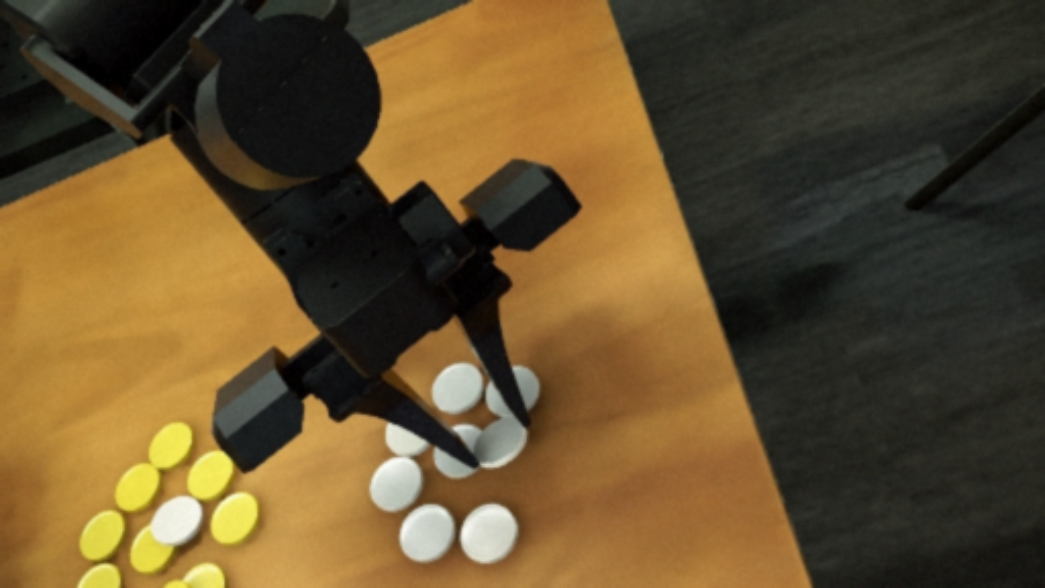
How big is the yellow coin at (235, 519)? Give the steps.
Real span ≈ 2.9 cm
Endpoints: (216, 539), (257, 498)
Span in the image = sqrt((257 - 216)^2 + (539 - 498)^2) = 58 px
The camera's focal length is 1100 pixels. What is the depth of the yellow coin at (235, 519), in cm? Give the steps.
Depth = focal length * real span / span in the image = 1100 * 2.9 / 58 = 55.0 cm
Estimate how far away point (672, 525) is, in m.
0.490
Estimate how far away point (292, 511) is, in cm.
56.8
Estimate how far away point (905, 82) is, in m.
1.522
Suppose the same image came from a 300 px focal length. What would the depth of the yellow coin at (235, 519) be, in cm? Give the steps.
Depth = focal length * real span / span in the image = 300 * 2.9 / 58 = 15.0 cm
